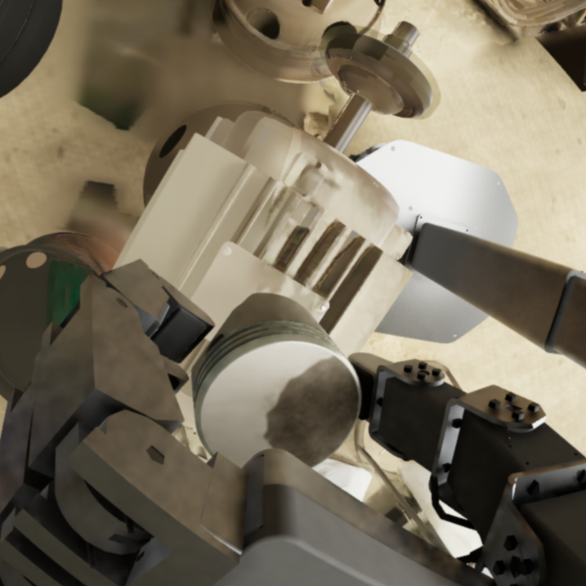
(1) Tell me the distance between the camera and the silver metal engine piston located at (284, 351). Use a full sentence.
Solution: The silver metal engine piston located at (284, 351) is at a depth of 15.6 centimetres.
(2) What depth does the camera see the metal disc located at (411, 94) at? Use a full sentence.
Solution: The camera's distance to the metal disc located at (411, 94) comes out to 27.5 centimetres.
(3) Checking: how far is the silver metal engine piston located at (284, 351) from the metal disc located at (411, 94)? Use a full sentence.
Solution: The real-world distance between the silver metal engine piston located at (284, 351) and the metal disc located at (411, 94) is approximately 21.9 centimetres.
(4) Which has the larger depth value, point (537, 540) or the thin curved band located at (413, 516)? Use a full sentence.
Solution: Between point (537, 540) and the thin curved band located at (413, 516), the one lying at greater depth is the thin curved band located at (413, 516).
(5) need distance point (418, 208) to the thin curved band located at (413, 516)
Use a full sentence.
Solution: distance from point (418, 208) to the thin curved band located at (413, 516) is roughly 101.3 centimetres
(6) distance camera point (85, 433)
Use a full sentence.
Solution: Point (85, 433) appears at a camera distance of 6.6 centimetres.
(7) Order point (231, 571) and point (368, 375) by distance to the camera: which is closest? Use a full sentence.
Solution: Between point (231, 571) and point (368, 375), the one that comes first in depth is point (231, 571).
